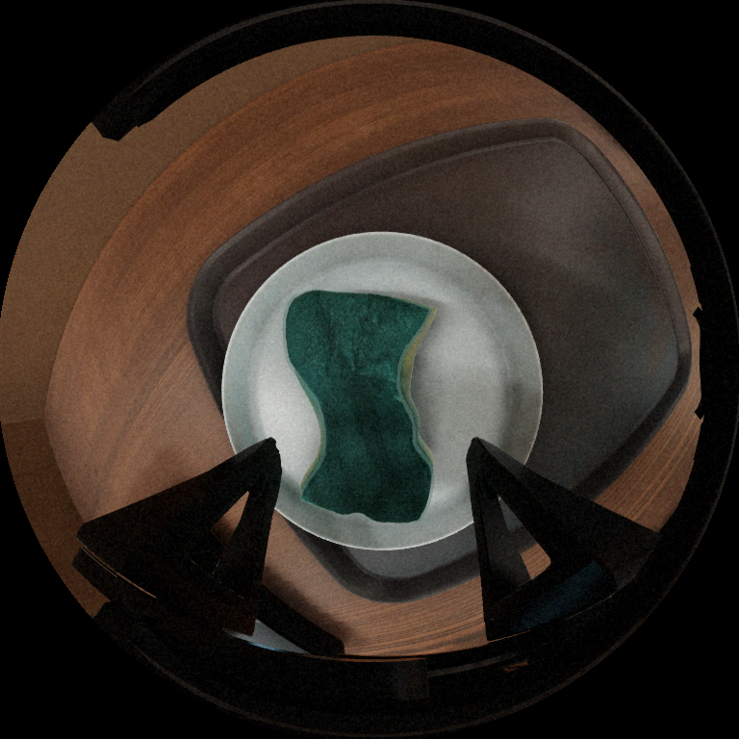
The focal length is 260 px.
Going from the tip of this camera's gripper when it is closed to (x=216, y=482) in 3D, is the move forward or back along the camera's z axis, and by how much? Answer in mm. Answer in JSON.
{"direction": "back", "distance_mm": 43}

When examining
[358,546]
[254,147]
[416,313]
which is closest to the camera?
[416,313]

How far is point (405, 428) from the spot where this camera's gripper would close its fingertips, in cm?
2.2

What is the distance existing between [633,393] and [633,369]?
21mm

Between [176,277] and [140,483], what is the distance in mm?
222

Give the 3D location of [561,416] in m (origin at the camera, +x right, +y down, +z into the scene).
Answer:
(0.134, 0.033, 0.143)

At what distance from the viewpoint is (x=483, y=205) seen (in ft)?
0.467

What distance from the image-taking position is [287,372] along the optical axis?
0.151 metres

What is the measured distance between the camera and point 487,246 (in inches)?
5.66

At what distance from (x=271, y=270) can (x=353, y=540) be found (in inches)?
7.23

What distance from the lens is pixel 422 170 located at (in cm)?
14.5

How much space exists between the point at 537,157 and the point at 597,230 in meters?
0.081

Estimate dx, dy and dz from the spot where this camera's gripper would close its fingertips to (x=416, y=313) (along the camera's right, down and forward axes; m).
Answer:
(0.019, -0.057, 0.009)

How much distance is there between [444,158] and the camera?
14.1cm

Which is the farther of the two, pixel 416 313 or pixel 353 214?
pixel 353 214

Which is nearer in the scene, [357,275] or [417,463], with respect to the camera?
[417,463]

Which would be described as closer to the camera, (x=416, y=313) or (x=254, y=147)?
(x=416, y=313)

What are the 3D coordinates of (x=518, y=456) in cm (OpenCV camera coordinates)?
(8.7, 5.1, 12.7)

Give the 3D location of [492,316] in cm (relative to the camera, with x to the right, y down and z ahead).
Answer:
(7.2, -3.1, 13.6)

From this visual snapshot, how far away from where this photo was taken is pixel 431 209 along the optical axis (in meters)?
0.146

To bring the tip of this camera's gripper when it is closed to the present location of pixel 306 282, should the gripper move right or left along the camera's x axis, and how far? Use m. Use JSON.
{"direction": "left", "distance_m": 0.039}

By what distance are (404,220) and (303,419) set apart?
142 mm

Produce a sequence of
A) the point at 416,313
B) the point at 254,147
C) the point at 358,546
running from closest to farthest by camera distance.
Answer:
the point at 416,313, the point at 358,546, the point at 254,147

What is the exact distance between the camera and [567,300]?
140 millimetres

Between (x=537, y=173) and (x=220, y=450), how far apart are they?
0.340 metres

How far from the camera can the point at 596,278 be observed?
0.136 meters

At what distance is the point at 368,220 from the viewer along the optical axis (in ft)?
0.493
